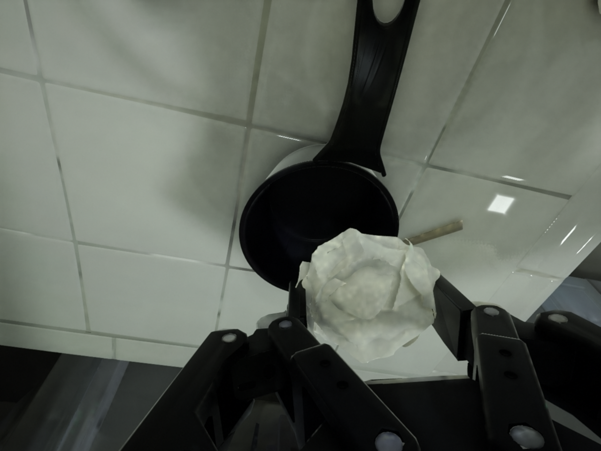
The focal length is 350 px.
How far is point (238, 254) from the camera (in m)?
0.257
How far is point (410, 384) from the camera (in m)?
0.091
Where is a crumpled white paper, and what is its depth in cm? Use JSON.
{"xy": [385, 277], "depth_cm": 13.4}
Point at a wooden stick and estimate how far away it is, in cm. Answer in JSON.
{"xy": [443, 229], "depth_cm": 24.2}
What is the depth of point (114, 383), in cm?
117.2
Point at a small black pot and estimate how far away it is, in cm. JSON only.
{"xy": [275, 225], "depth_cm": 23.6}
